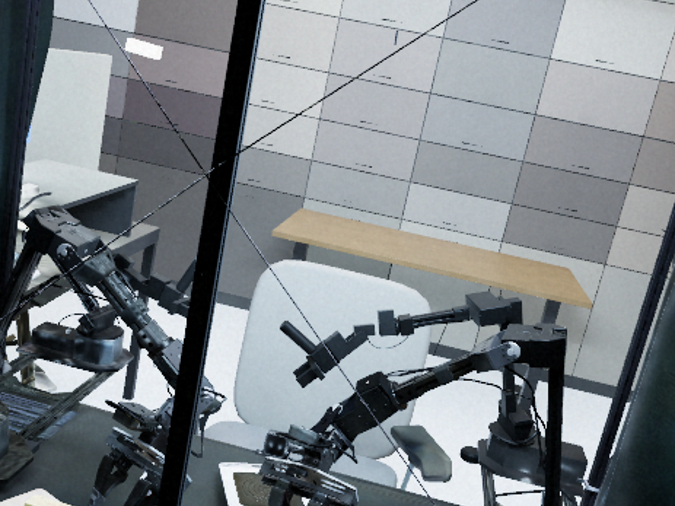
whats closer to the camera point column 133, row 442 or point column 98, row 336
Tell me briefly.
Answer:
Point column 133, row 442 is closer.
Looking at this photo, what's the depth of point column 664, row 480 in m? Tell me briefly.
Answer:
The camera is 1.26 meters from point column 664, row 480.
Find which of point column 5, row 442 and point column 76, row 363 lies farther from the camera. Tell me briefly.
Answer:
The more distant is point column 76, row 363.
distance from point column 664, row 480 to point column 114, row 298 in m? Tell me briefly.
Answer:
Roughly 0.90 meters.
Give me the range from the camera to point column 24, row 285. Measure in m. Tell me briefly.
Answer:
1.22 meters, roughly.
